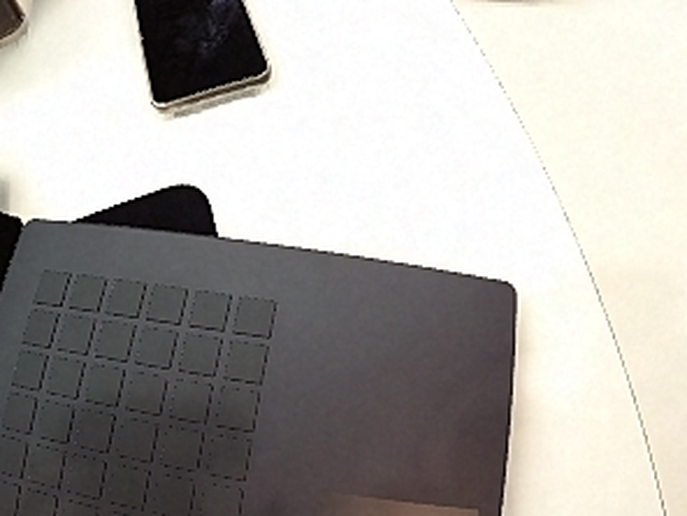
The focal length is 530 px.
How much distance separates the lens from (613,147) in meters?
0.309

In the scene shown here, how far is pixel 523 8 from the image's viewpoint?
352 mm

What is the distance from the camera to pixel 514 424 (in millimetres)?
243

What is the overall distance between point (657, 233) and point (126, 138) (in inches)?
12.87

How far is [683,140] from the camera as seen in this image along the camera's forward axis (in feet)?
1.040

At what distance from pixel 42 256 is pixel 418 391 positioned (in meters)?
0.202

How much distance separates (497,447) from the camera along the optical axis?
220mm

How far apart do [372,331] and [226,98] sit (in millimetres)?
170

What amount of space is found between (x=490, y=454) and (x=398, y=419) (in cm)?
4.6

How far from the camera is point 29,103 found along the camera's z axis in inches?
12.18

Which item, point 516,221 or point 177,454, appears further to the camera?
point 516,221

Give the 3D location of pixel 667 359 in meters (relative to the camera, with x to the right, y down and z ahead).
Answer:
(0.185, 0.050, 0.258)

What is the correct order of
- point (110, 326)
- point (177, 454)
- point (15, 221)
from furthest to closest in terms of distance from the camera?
point (15, 221) > point (110, 326) > point (177, 454)

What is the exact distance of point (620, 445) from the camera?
0.788ft

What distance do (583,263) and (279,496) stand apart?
203mm

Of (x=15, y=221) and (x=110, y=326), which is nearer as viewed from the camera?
(x=110, y=326)

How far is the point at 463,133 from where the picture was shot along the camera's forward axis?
304mm

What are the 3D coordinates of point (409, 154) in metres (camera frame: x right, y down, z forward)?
(0.037, -0.059, 0.297)

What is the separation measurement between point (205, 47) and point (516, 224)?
0.216 metres

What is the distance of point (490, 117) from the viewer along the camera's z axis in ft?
1.017

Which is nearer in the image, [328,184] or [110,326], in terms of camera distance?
[110,326]

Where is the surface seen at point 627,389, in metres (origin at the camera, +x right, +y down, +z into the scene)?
(0.155, 0.066, 0.251)

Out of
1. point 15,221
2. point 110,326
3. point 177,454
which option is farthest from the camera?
point 15,221
